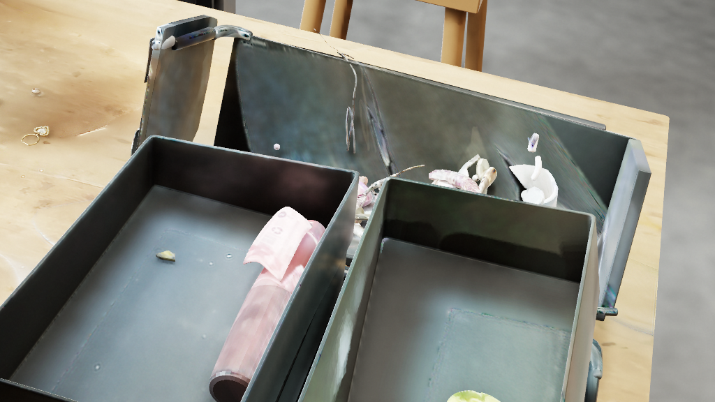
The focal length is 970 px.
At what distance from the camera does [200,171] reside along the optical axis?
1.478ft

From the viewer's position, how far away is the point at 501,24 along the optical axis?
226.6cm

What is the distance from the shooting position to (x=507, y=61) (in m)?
2.15

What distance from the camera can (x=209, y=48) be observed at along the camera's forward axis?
1.833ft

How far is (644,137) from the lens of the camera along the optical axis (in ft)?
2.43

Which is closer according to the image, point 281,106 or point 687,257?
point 281,106

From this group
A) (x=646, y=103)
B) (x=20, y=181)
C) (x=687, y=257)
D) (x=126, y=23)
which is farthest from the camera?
(x=646, y=103)

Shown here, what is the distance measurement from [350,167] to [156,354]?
21.0 cm

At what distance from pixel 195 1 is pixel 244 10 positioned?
50.35 inches

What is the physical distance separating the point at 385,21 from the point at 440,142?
171.9 centimetres

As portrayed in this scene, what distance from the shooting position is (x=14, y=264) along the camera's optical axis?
0.59 m

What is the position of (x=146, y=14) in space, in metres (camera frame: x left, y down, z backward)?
(0.175, -0.155, -0.805)

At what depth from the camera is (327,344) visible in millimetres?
353

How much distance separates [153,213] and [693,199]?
1.59 meters

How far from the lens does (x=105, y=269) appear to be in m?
0.42

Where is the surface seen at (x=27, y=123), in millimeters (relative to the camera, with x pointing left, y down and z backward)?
(234, -55, -688)

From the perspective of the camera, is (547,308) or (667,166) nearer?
(547,308)
